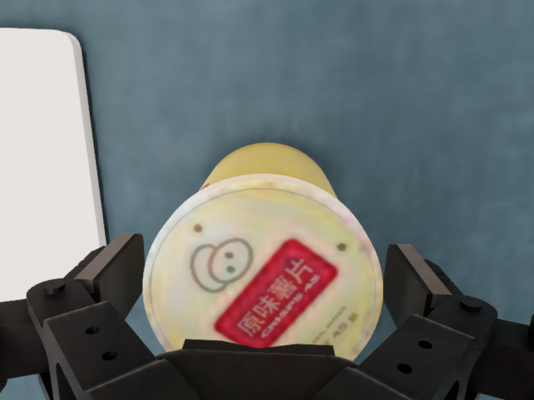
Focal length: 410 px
I can touch the spot at 184,3 with my fingertips by moving 3.6 cm left, 9.5 cm up and 5.7 cm forward.
The lateral and vertical move bringing the gripper in line with the spot at 350,56 is 3.7 cm right and 7.2 cm up.
You point straight at the spot at 35,115 after moving 10.5 cm left and 4.7 cm up.
Along the gripper's pointing direction, the spot at 35,115 lies ahead of the fingertips by 4.8 cm.
Counting only the direction the gripper points, the spot at 350,56 is ahead of the jaw tips by 5.7 cm.
